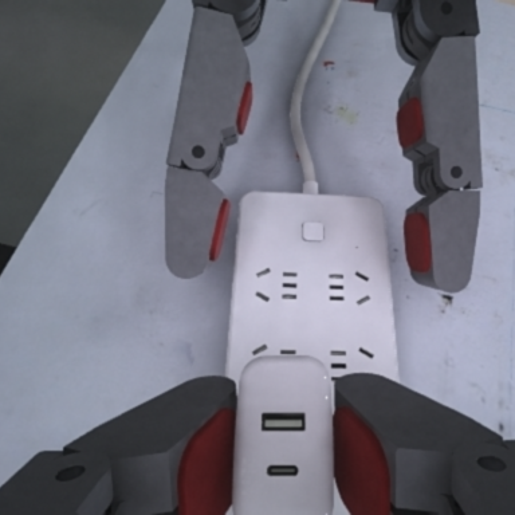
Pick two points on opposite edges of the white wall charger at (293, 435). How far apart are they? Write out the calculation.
Physical size ≈ 2.8 cm
Endpoints: (235, 435), (332, 435)
Size in pixels = 332 − 235 = 97 px
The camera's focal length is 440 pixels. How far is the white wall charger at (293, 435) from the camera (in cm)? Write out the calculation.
Distance from the camera = focal length × physical size / size in pixels = 440 × 2.8 / 97 = 12.7 cm
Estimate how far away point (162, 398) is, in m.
0.133
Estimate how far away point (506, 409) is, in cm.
24.1
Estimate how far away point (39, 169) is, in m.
1.163
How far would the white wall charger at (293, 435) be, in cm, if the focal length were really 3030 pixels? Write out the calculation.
Distance from the camera = focal length × physical size / size in pixels = 3030 × 2.8 / 97 = 87.5 cm
